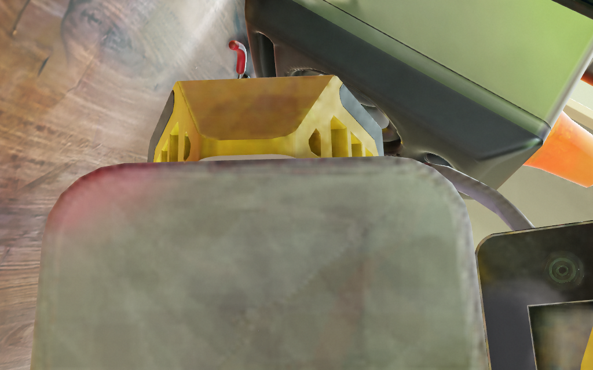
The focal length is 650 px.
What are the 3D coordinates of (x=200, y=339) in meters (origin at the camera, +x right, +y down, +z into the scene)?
(-0.013, 0.021, 0.090)

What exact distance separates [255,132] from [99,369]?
4.3cm

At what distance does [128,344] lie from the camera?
0.090 meters

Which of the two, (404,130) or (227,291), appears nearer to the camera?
(227,291)

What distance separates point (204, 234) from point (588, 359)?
59 millimetres

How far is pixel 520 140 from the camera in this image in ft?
1.649

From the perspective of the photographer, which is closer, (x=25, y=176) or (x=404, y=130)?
(x=25, y=176)

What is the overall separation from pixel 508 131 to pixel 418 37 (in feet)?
0.334

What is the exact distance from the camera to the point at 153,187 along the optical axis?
97 millimetres

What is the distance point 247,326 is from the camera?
0.090 meters

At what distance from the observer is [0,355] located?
52.7cm

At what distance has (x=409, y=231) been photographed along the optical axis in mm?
95

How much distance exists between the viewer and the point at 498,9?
52.5 cm

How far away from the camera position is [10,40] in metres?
0.335

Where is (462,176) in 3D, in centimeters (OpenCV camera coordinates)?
(6.8, -0.4, 26.6)

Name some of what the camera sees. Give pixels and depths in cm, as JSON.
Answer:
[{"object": "red-handled pliers", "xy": [231, 44], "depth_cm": 59.2}]

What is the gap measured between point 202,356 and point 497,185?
56.2cm
